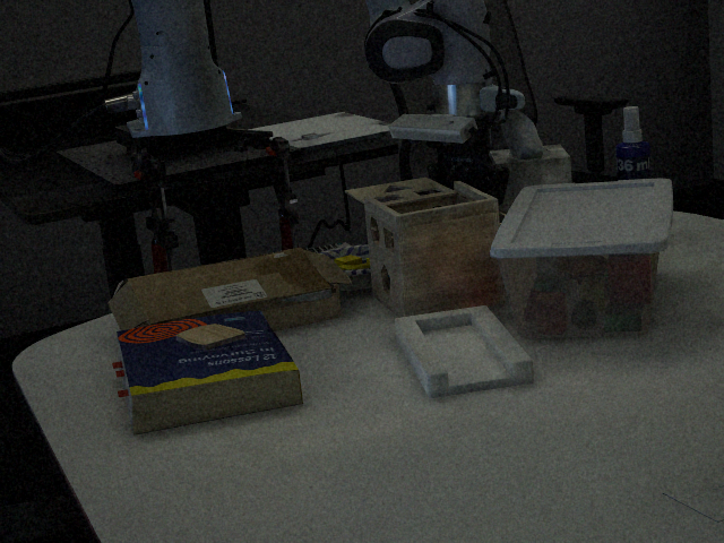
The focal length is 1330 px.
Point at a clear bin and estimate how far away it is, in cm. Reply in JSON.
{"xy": [602, 293], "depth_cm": 154.6}
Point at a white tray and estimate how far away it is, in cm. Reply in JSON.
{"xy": [464, 367], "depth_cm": 149.2}
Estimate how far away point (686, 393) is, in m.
1.377
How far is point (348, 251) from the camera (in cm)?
196.2
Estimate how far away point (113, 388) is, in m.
1.578
